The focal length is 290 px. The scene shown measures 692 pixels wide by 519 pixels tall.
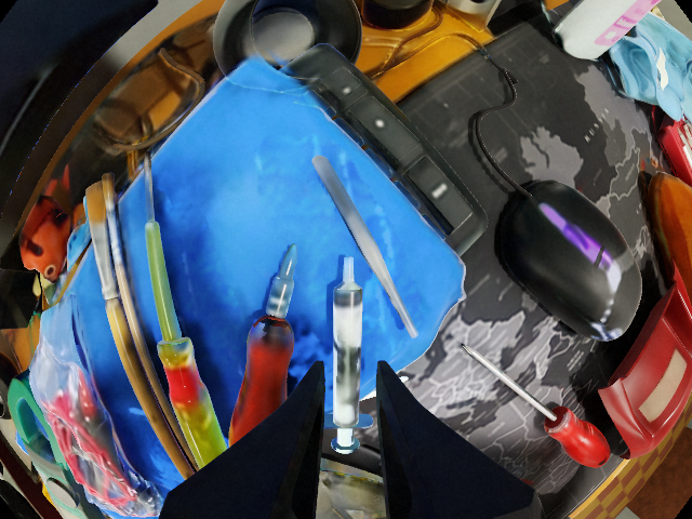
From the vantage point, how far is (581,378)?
0.147 m

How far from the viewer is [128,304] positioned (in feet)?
0.343

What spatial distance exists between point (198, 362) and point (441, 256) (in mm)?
121

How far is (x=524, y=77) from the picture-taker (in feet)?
0.486

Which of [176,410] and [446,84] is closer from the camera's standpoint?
[176,410]

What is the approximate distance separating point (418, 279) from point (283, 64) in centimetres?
13.3

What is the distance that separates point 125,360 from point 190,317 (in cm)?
4.5

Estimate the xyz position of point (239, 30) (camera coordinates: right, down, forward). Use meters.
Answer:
(-0.044, -0.095, 0.088)

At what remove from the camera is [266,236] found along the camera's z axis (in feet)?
0.363

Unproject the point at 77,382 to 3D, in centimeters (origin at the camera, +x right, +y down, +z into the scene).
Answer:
(-14.4, 6.6, 9.7)

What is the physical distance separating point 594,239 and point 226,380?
0.200 m

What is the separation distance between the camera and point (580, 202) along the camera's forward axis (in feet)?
0.397

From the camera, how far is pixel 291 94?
0.385ft

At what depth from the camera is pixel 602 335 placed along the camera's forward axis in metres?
0.121

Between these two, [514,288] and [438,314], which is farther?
[514,288]

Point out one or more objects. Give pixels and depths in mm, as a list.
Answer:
- tweezers [370, 244]: 111 mm
- plastic syringe [353, 292]: 105 mm
- red handled screwdriver [581, 431]: 125 mm
- wooden brush [96, 201]: 102 mm
- yellow handled screwdriver [185, 380]: 106 mm
- thin brush [114, 235]: 101 mm

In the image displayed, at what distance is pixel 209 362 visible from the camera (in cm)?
11.8
